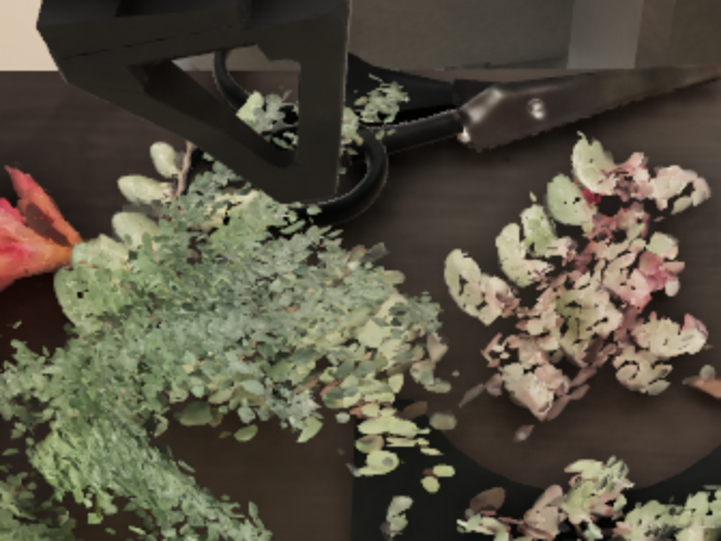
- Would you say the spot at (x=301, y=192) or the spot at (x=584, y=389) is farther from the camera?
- The spot at (x=584, y=389)
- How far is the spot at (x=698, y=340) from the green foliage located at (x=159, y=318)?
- 174 millimetres
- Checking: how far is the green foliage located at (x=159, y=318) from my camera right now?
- 789 millimetres
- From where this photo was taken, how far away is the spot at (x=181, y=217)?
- 789 millimetres
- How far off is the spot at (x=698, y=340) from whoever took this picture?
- 875 millimetres
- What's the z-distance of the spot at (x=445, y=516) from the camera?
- 861 millimetres
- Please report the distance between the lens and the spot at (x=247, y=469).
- 871 millimetres
